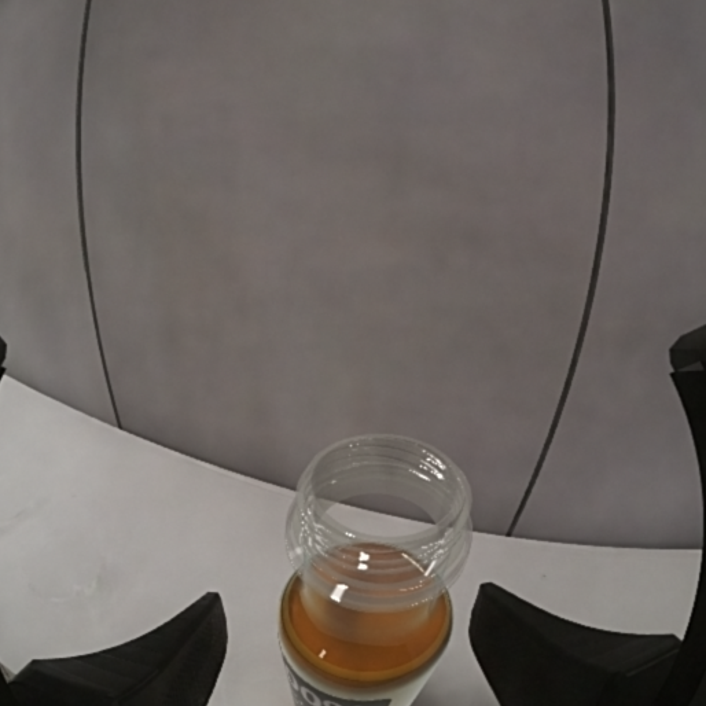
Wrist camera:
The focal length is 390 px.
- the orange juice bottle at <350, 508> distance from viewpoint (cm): 9.8
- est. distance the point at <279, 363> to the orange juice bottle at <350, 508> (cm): 18.6
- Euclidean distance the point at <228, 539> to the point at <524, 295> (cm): 26.3
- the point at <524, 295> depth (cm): 20.4
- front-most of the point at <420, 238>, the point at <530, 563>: point at <420, 238>
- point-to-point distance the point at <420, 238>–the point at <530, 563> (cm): 24.4
